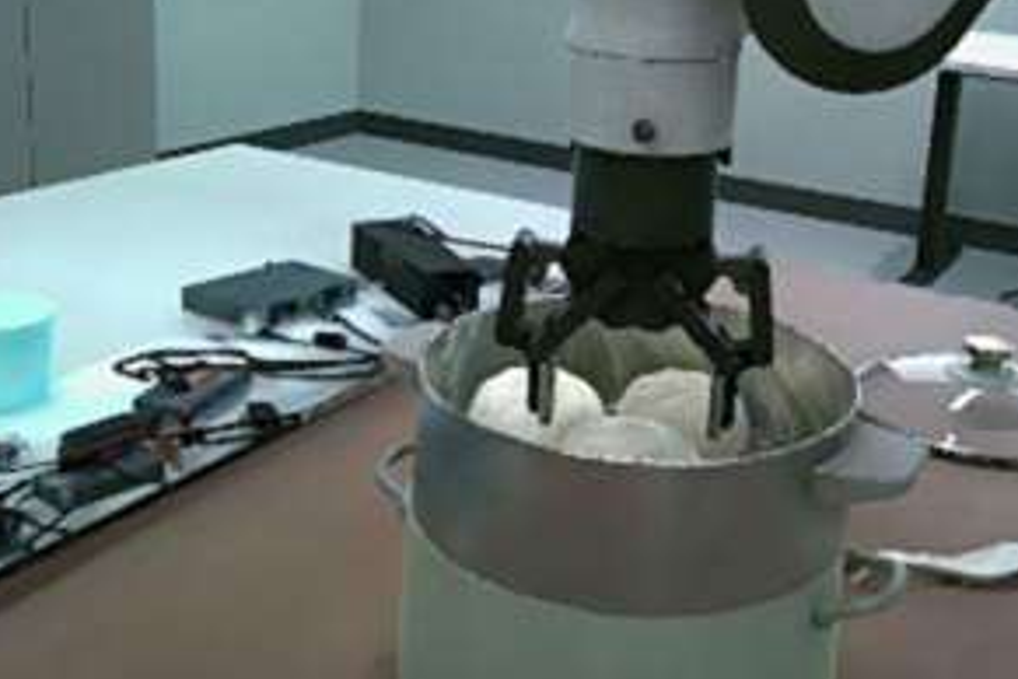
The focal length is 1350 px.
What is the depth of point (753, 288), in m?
0.698
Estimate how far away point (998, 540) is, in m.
1.010
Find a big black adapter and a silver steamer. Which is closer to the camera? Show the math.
Big black adapter: at (435, 278), depth ≈ 136.9 cm
Silver steamer: at (592, 540), depth ≈ 62.8 cm
Compare the depths: 62.8 < 136.9
Closer: silver steamer
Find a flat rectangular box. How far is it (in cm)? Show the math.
Location: (257, 299)
Edges: (199, 315), (356, 276)
Size in the image = √((356 − 199)² + (315 − 276)²) = 162 px
True size ≈ 16.2 cm
Distance from the camera = focal length × true size / size in the image = 1350 × 16.2 / 162 = 135.0 cm
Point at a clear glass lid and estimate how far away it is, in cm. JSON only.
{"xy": [1012, 421], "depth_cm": 115.3}
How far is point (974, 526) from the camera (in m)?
1.029
